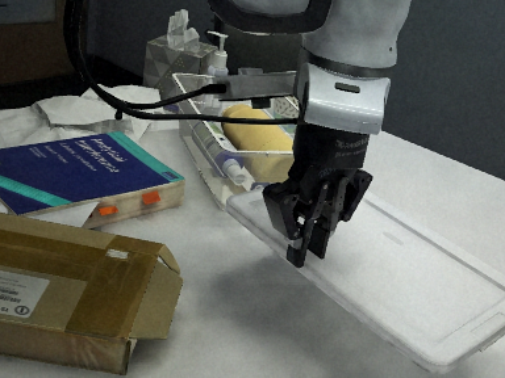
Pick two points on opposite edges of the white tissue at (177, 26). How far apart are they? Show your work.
Physical size ~ 6.8 cm
Edge pixels: (172, 15), (187, 48)
Apparent size = sqrt((187 - 172)**2 + (48 - 15)**2) = 36 px
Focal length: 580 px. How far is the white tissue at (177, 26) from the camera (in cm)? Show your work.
Depth = focal length * physical size / apparent size = 580 * 6.8 / 36 = 109.6 cm
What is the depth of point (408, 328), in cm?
55.2
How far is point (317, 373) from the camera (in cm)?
62.8
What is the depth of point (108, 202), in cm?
76.8
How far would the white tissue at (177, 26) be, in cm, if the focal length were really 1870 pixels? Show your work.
Depth = focal length * physical size / apparent size = 1870 * 6.8 / 36 = 353.2 cm
